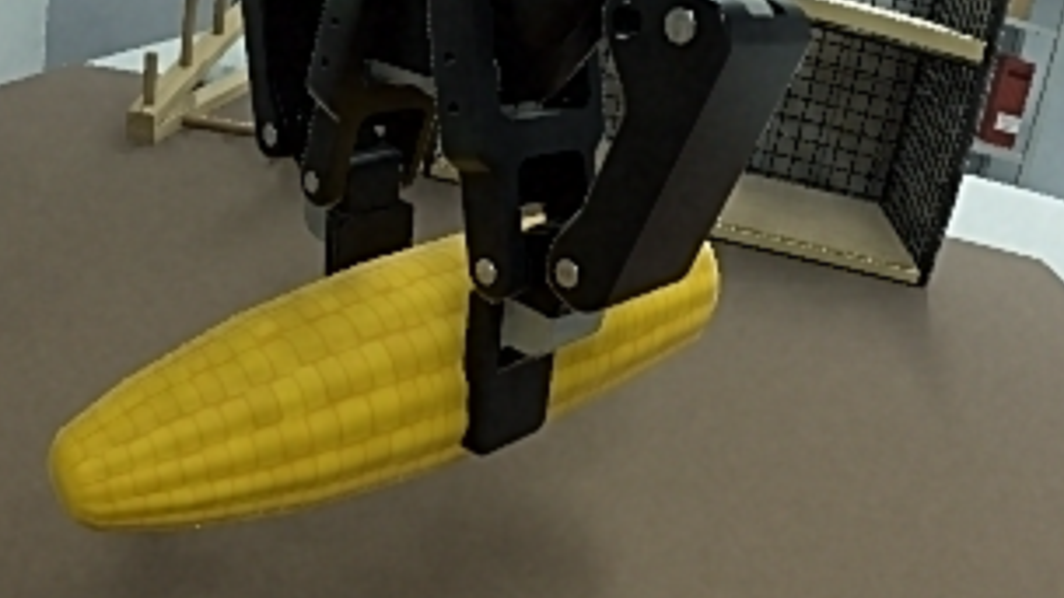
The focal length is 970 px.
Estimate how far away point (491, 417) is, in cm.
19.6
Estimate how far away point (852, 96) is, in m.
0.685
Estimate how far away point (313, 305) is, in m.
0.182
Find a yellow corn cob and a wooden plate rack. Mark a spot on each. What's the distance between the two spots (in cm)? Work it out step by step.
Yellow corn cob: at (393, 410), depth ≈ 18.1 cm
Wooden plate rack: at (162, 106), depth ≈ 53.7 cm
Gap in the image plane ≈ 26.3 cm
Depth gap = 53.7 - 18.1 = 35.6 cm
Distance = √(gap in the image plane² + depth gap²) = √(26.3² + 35.6²) = 44.3 cm
